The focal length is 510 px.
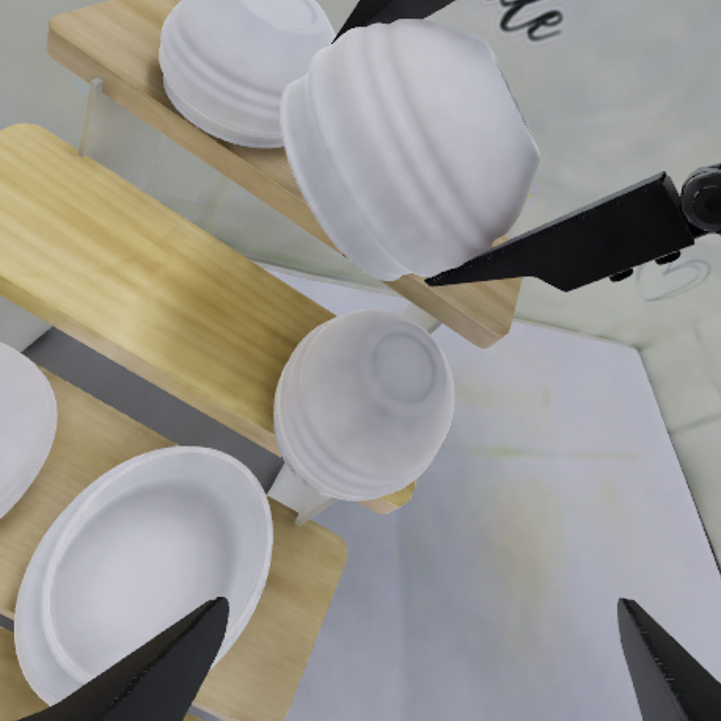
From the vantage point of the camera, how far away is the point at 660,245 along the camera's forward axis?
0.260 ft

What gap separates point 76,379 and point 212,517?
0.149 m

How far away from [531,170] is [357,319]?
0.093m

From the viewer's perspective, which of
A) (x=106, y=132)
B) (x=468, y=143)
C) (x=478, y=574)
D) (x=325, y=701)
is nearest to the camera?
(x=468, y=143)

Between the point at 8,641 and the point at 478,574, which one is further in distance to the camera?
the point at 478,574

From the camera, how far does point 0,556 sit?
0.206 meters

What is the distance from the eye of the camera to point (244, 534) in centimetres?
20.6

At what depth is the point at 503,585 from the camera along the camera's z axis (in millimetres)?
374

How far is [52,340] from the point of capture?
0.326m

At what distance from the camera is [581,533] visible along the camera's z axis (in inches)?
16.19

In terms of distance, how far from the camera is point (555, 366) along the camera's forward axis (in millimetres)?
467

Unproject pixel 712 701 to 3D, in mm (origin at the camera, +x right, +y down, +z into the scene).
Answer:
(46, 39, 73)

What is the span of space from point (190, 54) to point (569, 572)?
0.393 m

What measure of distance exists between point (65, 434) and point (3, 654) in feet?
0.230

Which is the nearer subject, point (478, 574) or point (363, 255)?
point (363, 255)

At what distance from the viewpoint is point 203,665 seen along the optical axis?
111 mm

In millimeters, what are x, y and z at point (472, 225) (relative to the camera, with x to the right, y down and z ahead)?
(23, -29, 97)

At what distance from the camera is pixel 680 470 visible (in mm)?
479

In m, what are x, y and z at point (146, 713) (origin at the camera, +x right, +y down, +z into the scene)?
(-0.024, 0.040, 0.096)

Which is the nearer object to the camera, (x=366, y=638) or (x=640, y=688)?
(x=640, y=688)

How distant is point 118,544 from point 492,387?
0.287 m

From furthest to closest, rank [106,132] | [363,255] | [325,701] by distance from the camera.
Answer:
[325,701], [106,132], [363,255]

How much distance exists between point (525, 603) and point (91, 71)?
37.4cm
